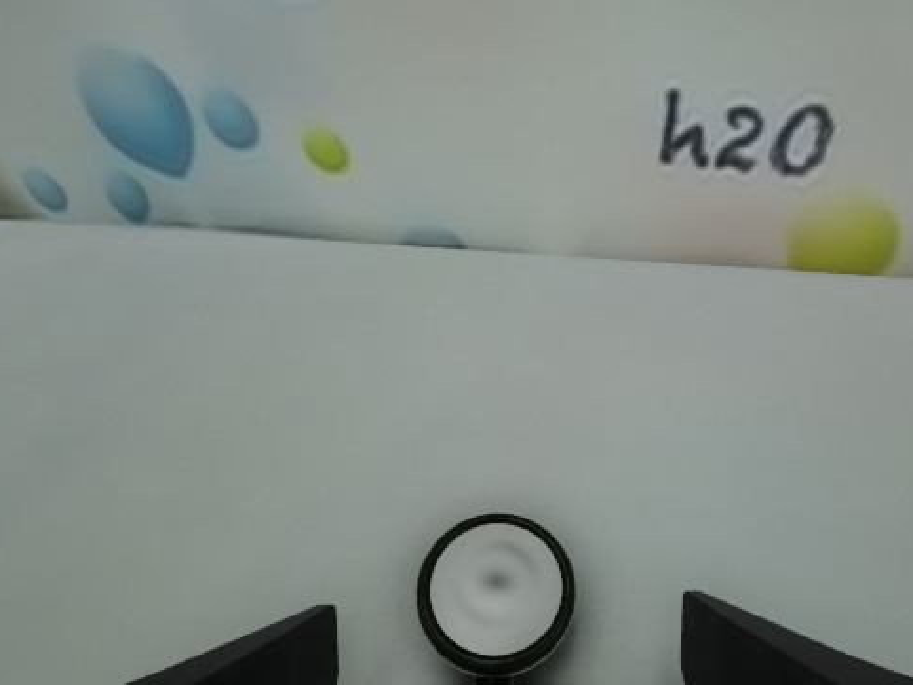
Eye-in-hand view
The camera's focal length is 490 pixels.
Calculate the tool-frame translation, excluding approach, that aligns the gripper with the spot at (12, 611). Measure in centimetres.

Left by 12.0 cm / down by 1.8 cm.

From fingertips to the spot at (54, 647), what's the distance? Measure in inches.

Approx. 4.3 in.

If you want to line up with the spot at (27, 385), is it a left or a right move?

Left.

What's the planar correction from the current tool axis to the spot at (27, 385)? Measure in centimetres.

Left by 18.1 cm / up by 2.4 cm.

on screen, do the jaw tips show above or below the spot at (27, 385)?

Below.

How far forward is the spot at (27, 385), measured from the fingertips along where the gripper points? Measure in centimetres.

Approx. 10.0 cm.

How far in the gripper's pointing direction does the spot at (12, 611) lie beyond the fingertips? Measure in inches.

Approx. 1.3 in.

